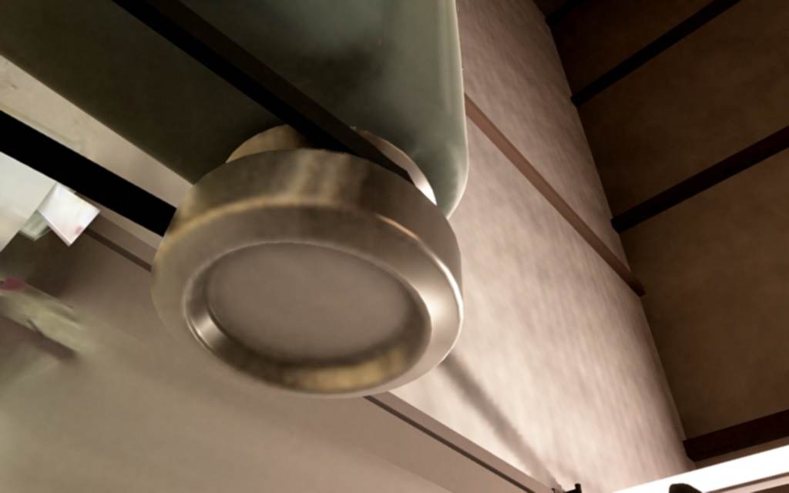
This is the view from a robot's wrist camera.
In this wrist-cam shot, is the sewing machine handwheel at [364, 291] on the left or the right side of the fingers?
My answer: left.
How far forward must the end effector still travel before its fingertips draw even with the spot at [355, 1]? In centimeters, please. Round it.
10 centimetres ahead.
if the hand moves 10 centimetres straight ahead, does it still fall short of the sewing machine handwheel at [364, 291]
(yes/no)
No.
Work out how far the gripper fingertips are from the spot at [129, 37]. In centimeters, please. Round it.
Roughly 14 centimetres.
left/right + up/down from the gripper's centerline to the spot at [355, 1]
In centimeters, please. Round it.
Slide 2 centimetres left and 9 centimetres up.
How far laterally do the gripper fingers have to travel to be aligned with the spot at [229, 282]? In centimeters, please. Round it.
5 centimetres left, approximately.
